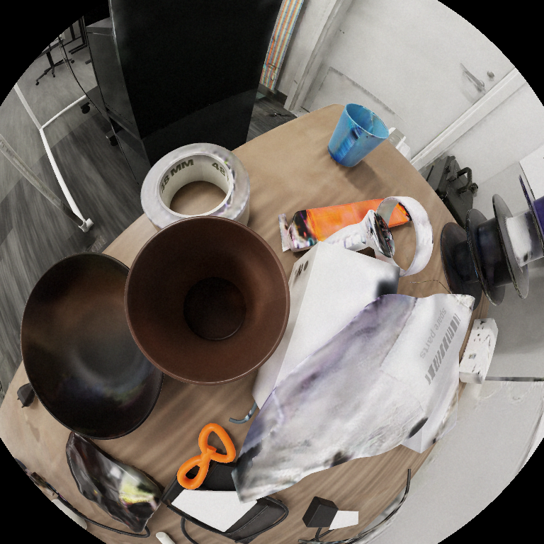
(1) What's nearer the camera in this picture, the filament spool near <482, 230> or the dark brown cup near <239, 315>? Reply in plain English.
Solution: Weighing the filament spool near <482, 230> against the dark brown cup near <239, 315> for camera distance, the nearer is the dark brown cup.
(2) Checking: how far is the plastic bag near <356, 418> from my camera right now? Answer in inches. Reply in plain English.
Solution: Along the camera's viewing axis, the plastic bag near <356, 418> is 5.6 inches out.
(3) How far apart are the plastic bag near <356, 418> and the filament spool near <482, 230> in real space, point to point? Answer in inches. Reply in plain English.
Solution: The plastic bag near <356, 418> and the filament spool near <482, 230> sit about 15.1 inches from each other.
